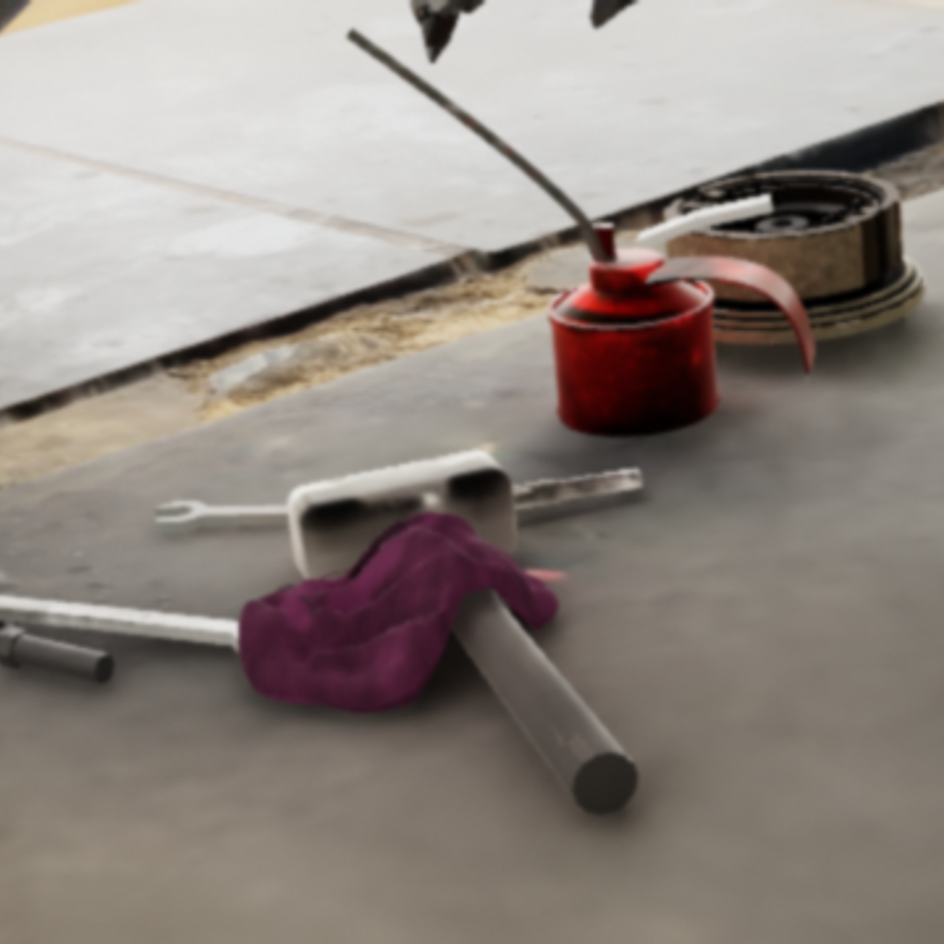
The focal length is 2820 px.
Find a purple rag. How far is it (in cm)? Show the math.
Location: (378, 641)
Edges: (257, 692), (508, 555)
Apparent span = sqrt((508 - 257)**2 + (692 - 555)**2) = 286 px
Physical span ~ 12.1 cm
Distance = focal length * physical span / apparent span = 2820 * 12.1 / 286 = 119.3 cm
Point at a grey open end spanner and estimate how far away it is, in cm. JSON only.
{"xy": [271, 515], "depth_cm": 136.1}
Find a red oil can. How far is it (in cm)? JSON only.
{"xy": [630, 350], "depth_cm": 140.7}
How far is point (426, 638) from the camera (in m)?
1.153
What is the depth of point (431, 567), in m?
1.179
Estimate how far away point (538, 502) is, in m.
1.332
